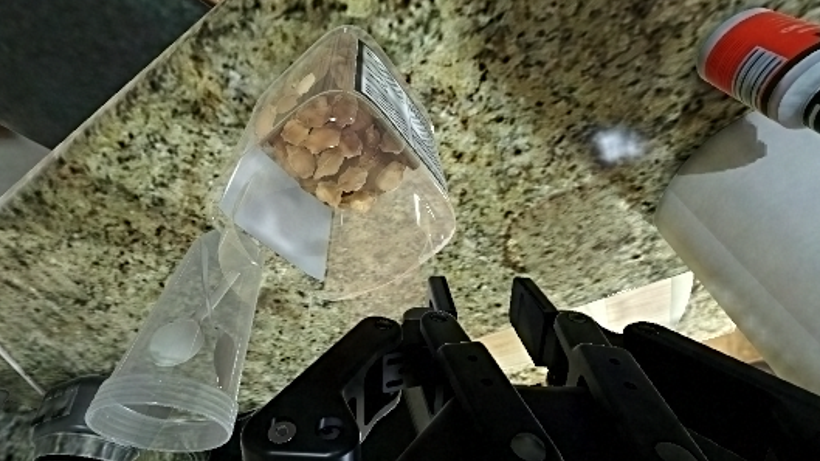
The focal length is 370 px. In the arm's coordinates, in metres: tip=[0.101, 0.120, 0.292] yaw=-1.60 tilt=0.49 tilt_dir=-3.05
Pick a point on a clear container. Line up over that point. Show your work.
Clear container: at (337, 100)
Spot straight below the gripper: (429, 108)
Offset right in the image ~ -0.060 m
Offset up in the image ~ 0.064 m
Image right, in the arm's axes = (cos(yaw), sin(yaw)) = (cos(-1.60), sin(-1.60)) = (-0.029, -1.000)
Image up, in the arm's axes = (-sin(yaw), cos(yaw)) = (1.000, -0.029)
Move = offset right * image right + offset up * image up = -0.060 * (-0.029, -1.000) + 0.064 * (1.000, -0.029) = (0.066, 0.058) m
Goal = tip + move = (0.101, 0.120) + (0.066, 0.058) = (0.167, 0.178) m
Distance to move = sqrt(0.066**2 + 0.058**2) = 0.088 m
Already lined up (within 0.02 m)? 0.088 >= 0.02, so no
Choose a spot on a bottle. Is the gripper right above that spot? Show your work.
Bottle: at (764, 64)
Spot straight below the gripper: (429, 108)
Offset right in the image ~ 0.200 m
Offset up in the image ~ 0.050 m
Image right, in the arm's axes = (cos(yaw), sin(yaw)) = (cos(-1.60), sin(-1.60)) = (-0.029, -1.000)
Image up, in the arm's axes = (-sin(yaw), cos(yaw)) = (1.000, -0.029)
Move = offset right * image right + offset up * image up = 0.200 * (-0.029, -1.000) + 0.050 * (1.000, -0.029) = (0.044, -0.201) m
Goal = tip + move = (0.101, 0.120) + (0.044, -0.201) = (0.145, -0.081) m
Distance to move = sqrt(0.044**2 + (-0.201)**2) = 0.206 m
Lined up (within 0.02 m)? 0.206 >= 0.02, so no
